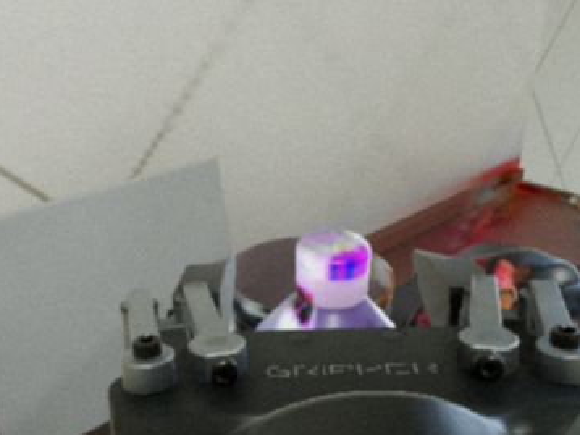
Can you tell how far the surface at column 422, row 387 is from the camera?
About 11.8 centimetres
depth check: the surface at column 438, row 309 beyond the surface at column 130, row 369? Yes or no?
Yes
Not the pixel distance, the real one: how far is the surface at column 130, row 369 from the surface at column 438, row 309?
About 10.2 centimetres
